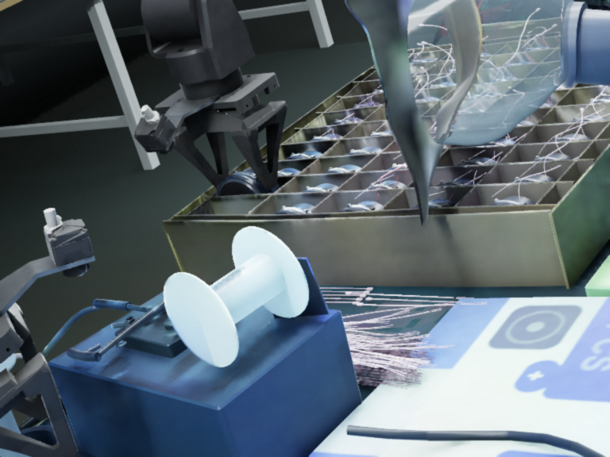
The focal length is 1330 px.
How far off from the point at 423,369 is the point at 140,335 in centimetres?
20.6

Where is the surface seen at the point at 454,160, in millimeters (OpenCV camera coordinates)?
(135, -61, 1201)

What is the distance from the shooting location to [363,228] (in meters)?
1.104

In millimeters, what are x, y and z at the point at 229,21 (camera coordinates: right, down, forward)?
(-67, -184, 1184)

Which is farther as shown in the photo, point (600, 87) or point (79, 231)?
point (600, 87)

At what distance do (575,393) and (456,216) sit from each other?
0.216 m

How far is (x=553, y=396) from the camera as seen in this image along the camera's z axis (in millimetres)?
880

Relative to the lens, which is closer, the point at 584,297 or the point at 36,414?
the point at 36,414

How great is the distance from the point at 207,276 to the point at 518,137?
1.026 feet

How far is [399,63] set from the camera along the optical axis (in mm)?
1006

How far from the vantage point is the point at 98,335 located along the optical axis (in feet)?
3.306

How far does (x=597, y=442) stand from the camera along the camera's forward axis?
2.673 feet

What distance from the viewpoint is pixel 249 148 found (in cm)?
119.8

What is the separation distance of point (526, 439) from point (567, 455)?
0.030m

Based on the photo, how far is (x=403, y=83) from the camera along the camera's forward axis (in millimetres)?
1013

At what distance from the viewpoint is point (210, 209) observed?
4.154ft

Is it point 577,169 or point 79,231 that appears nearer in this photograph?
point 79,231

